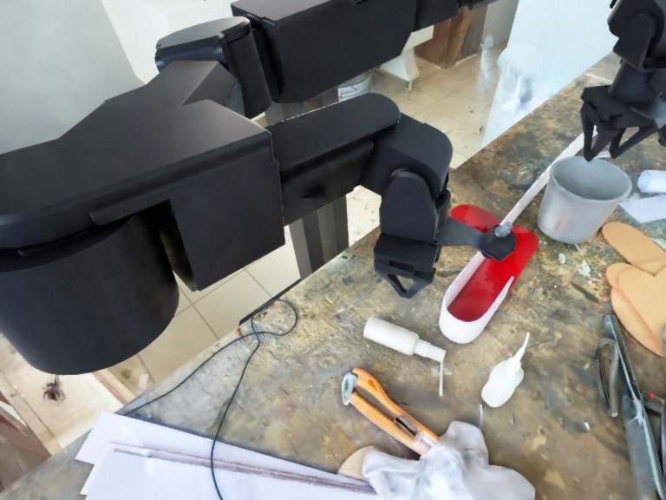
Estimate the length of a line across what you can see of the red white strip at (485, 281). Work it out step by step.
Actual size ~ 7.2 cm
Endpoints: (464, 268), (505, 295)
Size in the image = sqrt((505 - 464)**2 + (295 - 268)**2) = 49 px
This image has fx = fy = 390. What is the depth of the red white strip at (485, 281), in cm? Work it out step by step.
Depth = focal length * actual size / size in the image = 390 * 7.2 / 49 = 57.3 cm
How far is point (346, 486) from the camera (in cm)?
44.8
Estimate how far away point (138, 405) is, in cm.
54.3
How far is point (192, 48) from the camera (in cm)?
42.6
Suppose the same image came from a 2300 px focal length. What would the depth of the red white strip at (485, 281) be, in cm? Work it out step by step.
Depth = focal length * actual size / size in the image = 2300 * 7.2 / 49 = 338.0 cm
